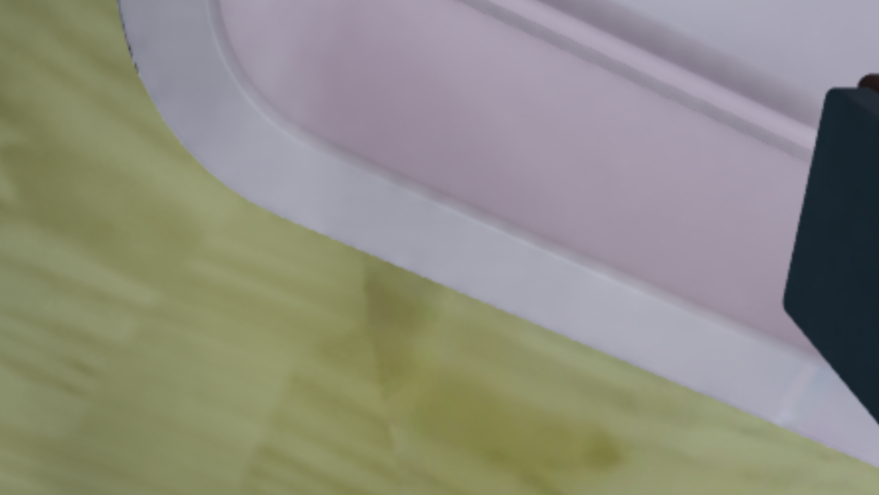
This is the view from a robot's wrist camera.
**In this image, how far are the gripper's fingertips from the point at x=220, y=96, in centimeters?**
3.2 centimeters

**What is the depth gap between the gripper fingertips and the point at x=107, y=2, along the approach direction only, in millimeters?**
172 millimeters

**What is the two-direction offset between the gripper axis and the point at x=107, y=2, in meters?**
0.050 meters to the left, 0.020 meters down

